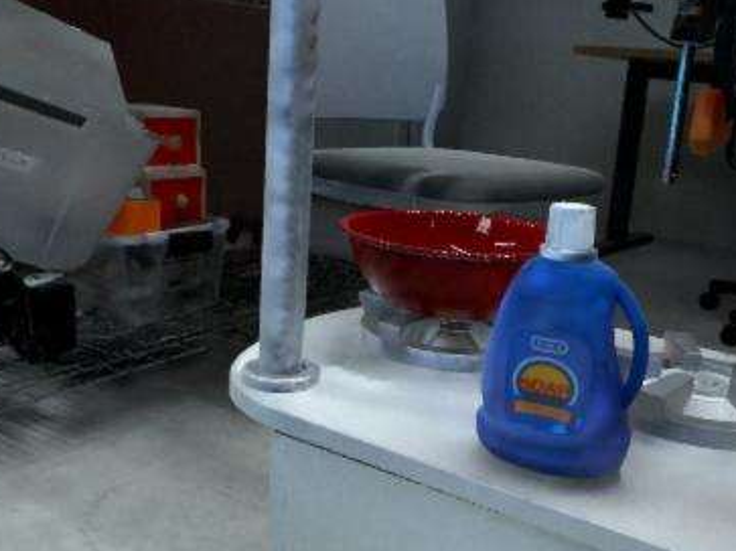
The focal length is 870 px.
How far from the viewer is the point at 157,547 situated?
44.49 inches

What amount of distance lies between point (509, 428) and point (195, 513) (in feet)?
3.00

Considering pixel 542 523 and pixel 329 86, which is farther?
pixel 329 86

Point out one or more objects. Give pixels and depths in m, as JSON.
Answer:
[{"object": "blue bottle", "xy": [546, 402], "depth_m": 0.389}]

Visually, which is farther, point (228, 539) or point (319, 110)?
point (319, 110)

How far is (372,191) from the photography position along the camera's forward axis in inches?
60.28

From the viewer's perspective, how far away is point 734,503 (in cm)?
38.3

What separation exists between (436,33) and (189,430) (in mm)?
968

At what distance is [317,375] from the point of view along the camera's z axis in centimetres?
50.1

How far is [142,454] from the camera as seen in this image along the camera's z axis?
139.8cm

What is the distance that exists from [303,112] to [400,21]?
143.2 cm

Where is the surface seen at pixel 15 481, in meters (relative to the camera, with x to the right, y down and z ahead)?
(-0.512, 0.300, 1.293)

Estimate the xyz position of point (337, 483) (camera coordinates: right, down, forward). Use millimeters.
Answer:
(-16, 108, 452)

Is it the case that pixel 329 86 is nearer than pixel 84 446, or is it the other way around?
pixel 84 446

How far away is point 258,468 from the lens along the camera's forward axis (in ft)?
4.48

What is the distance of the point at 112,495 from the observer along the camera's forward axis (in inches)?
49.73

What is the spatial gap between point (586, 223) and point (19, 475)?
1.16m

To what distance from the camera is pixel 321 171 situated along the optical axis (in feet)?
5.02
